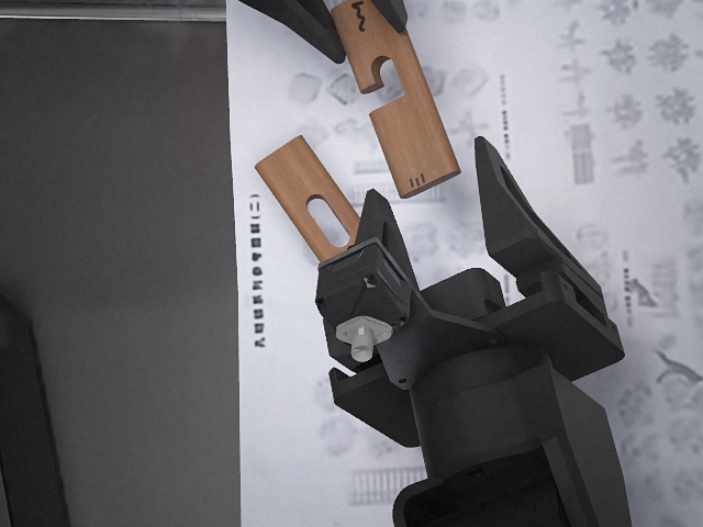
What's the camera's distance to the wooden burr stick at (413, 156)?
78.5 cm
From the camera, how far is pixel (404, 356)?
69.8 cm
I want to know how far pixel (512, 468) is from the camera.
68.7 cm
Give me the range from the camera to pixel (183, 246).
164.0 cm
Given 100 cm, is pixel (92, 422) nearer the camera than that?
no
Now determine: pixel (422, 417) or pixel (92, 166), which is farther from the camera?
pixel (92, 166)
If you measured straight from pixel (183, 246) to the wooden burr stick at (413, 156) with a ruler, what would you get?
87.3 cm
